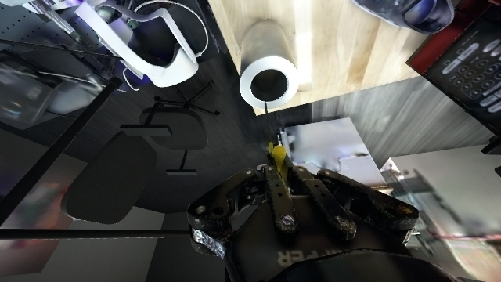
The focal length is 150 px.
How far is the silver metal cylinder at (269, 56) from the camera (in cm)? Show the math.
True size ≈ 17.5 cm
Edges: (269, 20), (269, 108)
Size in pixels = 108 - 20 = 88 px
Depth = focal length * true size / size in pixels = 150 * 17.5 / 88 = 29.8 cm
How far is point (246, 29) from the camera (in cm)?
31.7
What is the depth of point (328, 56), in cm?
36.3
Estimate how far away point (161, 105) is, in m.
1.04
